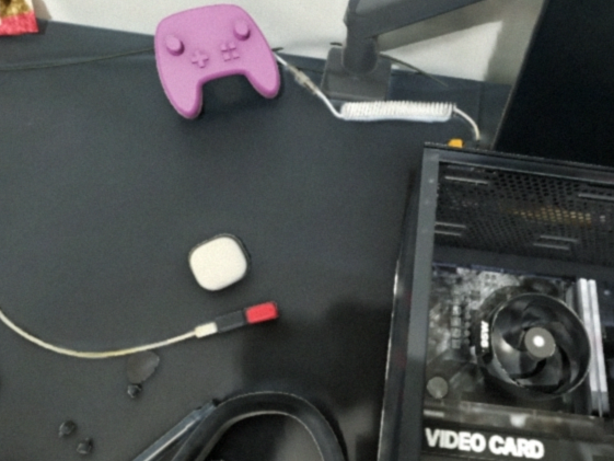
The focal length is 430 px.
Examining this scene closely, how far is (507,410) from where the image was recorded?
0.286 meters

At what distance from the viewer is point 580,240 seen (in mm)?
411

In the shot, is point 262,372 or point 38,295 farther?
point 38,295

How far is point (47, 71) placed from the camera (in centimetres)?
68.0

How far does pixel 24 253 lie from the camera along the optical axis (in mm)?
551

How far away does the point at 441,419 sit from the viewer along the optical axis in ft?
0.947

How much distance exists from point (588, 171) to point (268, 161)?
383 millimetres

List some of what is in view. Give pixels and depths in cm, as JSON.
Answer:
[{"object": "red usb drive", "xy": [252, 318], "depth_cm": 47.8}]

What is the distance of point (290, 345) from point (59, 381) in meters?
0.229

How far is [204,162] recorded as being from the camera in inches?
23.21

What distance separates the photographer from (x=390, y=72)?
0.624m

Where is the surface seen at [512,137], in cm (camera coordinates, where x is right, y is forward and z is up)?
(21.1, 40.6, 9.3)

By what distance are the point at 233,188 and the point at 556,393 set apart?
1.401 ft

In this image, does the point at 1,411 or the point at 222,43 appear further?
the point at 222,43

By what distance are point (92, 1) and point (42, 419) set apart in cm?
55.4

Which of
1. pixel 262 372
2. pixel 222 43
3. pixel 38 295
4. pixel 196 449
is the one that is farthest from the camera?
pixel 222 43

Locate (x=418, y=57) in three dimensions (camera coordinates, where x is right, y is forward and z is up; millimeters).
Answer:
(172, 626, 252)

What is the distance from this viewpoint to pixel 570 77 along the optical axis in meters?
0.353
